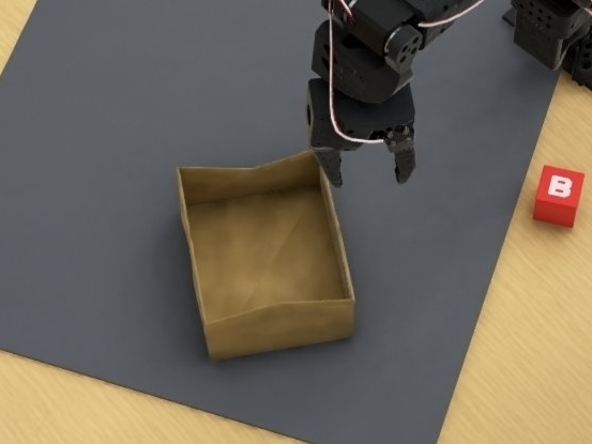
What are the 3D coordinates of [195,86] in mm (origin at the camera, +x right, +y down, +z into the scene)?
(-74, -101, 1518)

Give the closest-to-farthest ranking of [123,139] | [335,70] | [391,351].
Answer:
[335,70] < [391,351] < [123,139]

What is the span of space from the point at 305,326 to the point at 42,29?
0.332m

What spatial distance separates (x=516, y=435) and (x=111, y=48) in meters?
0.428

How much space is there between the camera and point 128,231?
1457 mm

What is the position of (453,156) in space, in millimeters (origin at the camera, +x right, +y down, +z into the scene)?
(114, -47, 1482)

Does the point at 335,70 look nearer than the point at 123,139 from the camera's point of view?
Yes

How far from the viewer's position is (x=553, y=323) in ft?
4.643

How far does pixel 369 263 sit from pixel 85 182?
8.50 inches

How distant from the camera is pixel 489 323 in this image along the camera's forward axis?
4.647ft

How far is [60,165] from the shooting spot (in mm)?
1486

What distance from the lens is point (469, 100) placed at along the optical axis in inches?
59.27

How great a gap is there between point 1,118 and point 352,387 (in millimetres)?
338

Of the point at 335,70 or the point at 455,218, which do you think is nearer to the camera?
the point at 335,70

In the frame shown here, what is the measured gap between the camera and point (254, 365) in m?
1.402

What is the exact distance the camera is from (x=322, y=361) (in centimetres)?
140.2

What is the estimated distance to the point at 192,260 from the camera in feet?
4.534
